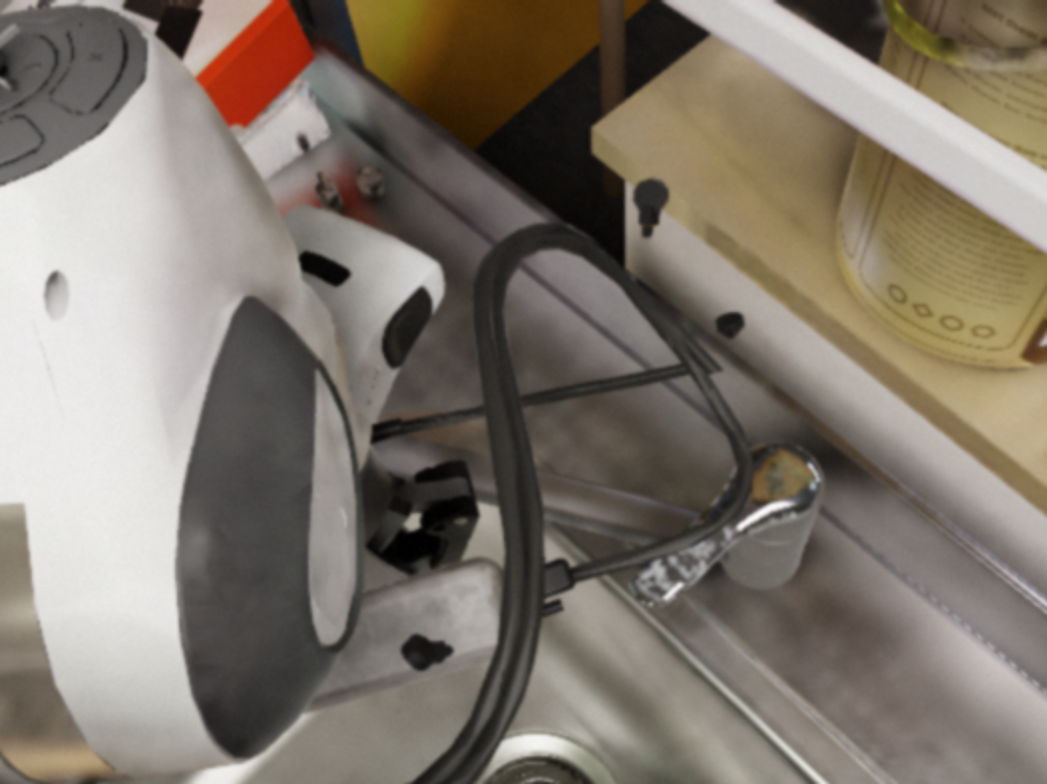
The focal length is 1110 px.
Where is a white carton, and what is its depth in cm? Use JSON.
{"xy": [293, 128], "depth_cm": 76.1}
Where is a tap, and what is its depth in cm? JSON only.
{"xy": [769, 562], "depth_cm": 57.3}
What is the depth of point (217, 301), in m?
0.257
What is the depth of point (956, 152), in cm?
36.6
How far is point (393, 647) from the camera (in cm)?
35.6
